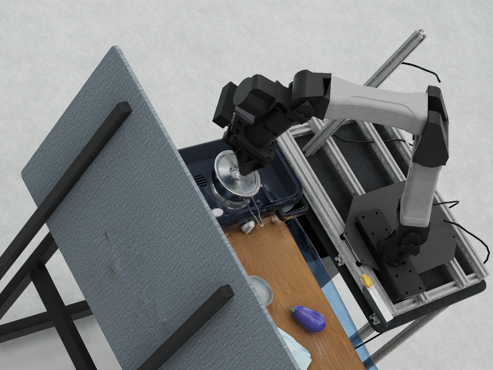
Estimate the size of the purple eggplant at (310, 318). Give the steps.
Real span ≈ 7.1 cm
Edge pixels: (293, 307), (324, 328)
Apparent span = √((324 − 293)² + (328 − 307)²) = 37 px
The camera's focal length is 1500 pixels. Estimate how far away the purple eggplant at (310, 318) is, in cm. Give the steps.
Depth = focal length × real span ÷ apparent span = 1500 × 7.1 ÷ 37 = 287.8 cm
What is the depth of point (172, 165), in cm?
253.8
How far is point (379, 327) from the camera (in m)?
3.04
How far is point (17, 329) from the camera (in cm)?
333.1
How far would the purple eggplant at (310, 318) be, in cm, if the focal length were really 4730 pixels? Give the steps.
Depth = focal length × real span ÷ apparent span = 4730 × 7.1 ÷ 37 = 907.6 cm
